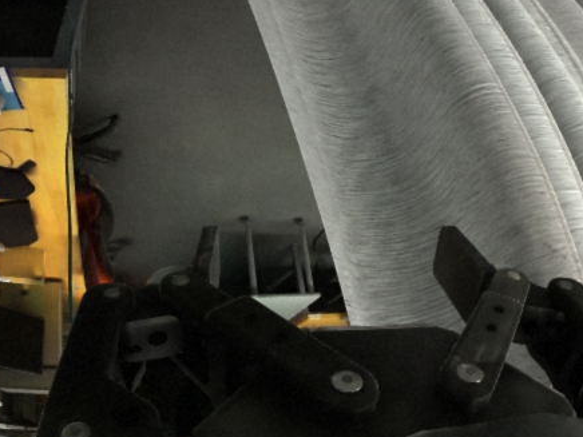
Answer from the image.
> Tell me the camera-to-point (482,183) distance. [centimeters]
about 25.3 centimeters
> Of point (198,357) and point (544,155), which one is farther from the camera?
point (544,155)
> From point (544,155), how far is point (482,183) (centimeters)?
about 8.1 centimeters
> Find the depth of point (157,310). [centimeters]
about 10.9 centimeters
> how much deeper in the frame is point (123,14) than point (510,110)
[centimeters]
about 144.4 centimeters
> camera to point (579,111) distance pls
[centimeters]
about 32.8 centimeters
